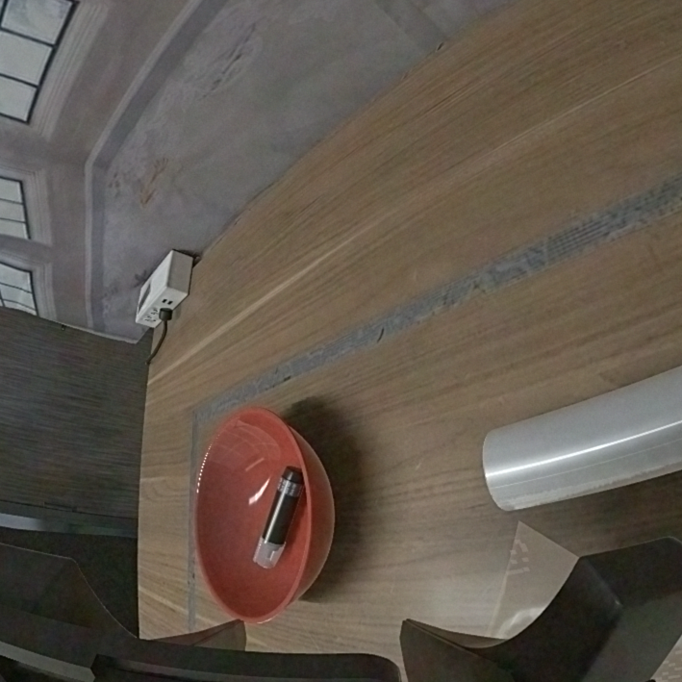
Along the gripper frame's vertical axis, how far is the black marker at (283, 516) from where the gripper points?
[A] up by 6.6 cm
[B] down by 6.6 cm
[B] down by 6.6 cm
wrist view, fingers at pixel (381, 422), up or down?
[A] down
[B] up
[B] up
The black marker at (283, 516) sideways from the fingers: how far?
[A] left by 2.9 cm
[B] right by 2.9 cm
[A] left by 2.9 cm
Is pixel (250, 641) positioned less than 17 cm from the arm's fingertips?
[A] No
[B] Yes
[A] No
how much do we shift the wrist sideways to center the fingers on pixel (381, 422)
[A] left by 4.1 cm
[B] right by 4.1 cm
[B] right by 4.1 cm
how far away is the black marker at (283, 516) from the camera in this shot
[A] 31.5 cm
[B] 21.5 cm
[A] 31.5 cm
